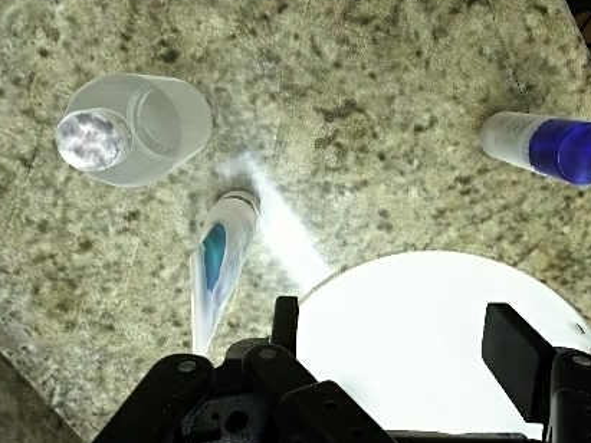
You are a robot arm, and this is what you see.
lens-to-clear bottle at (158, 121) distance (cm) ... 25.2
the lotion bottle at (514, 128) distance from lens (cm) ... 32.3
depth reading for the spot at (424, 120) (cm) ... 37.7
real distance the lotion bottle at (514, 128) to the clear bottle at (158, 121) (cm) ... 23.4
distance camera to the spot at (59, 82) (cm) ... 36.9
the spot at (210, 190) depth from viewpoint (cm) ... 39.1
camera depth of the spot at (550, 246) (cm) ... 40.4
